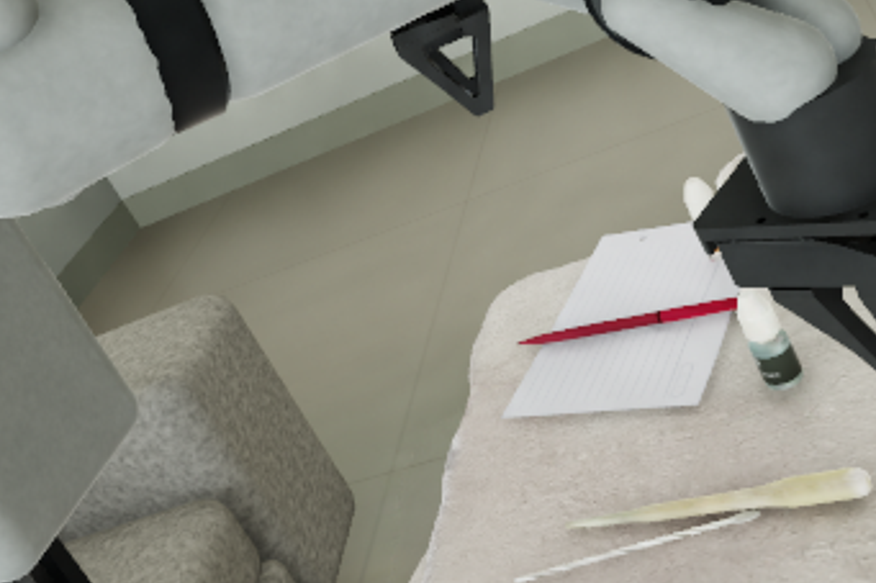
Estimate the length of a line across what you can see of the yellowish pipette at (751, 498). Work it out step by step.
Actual span ≈ 15.9 cm
Opposite edges: (565, 528), (870, 480)
Span in pixels = √((870 - 565)² + (528 - 480)²) = 309 px
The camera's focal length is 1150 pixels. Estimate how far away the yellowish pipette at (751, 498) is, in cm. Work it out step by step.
Depth = focal length · actual span / span in pixels = 1150 · 15.9 / 309 = 59.2 cm
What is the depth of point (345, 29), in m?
0.40
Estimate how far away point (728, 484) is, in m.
0.59
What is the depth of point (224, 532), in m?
1.55
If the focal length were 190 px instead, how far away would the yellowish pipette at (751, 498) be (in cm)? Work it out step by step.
Depth = focal length · actual span / span in pixels = 190 · 15.9 / 309 = 9.8 cm
